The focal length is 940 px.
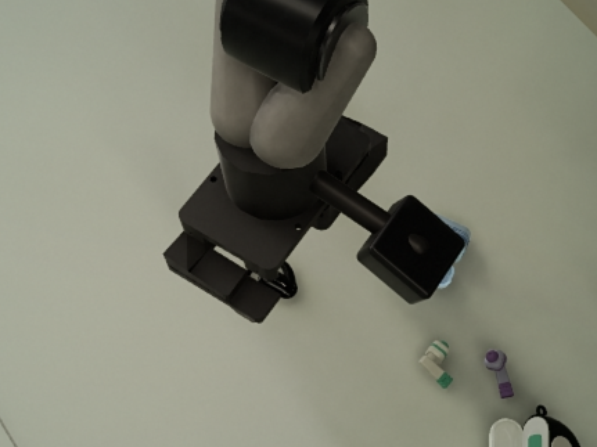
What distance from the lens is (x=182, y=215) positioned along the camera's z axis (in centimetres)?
51.3

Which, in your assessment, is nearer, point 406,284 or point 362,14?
point 362,14

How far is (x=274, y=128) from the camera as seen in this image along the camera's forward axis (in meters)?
0.453

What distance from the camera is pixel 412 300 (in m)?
0.490

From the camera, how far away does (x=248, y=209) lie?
506 mm

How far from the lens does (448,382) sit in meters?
0.656

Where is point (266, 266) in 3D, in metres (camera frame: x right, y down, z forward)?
(-0.017, 0.023, 0.494)

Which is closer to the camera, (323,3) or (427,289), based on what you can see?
(323,3)

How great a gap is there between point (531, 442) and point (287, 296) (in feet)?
0.649

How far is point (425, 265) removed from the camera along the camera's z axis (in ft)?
1.580

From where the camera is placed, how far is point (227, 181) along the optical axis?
1.634 feet

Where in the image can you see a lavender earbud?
(497, 361)

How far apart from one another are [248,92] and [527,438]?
320 mm

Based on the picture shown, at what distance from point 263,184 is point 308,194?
0.031m

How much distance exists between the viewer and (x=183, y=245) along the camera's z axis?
0.521m

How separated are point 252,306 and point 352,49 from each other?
6.30 inches

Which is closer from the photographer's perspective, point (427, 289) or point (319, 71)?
point (319, 71)

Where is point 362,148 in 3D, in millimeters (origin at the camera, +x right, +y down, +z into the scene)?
(36, -42, 528)
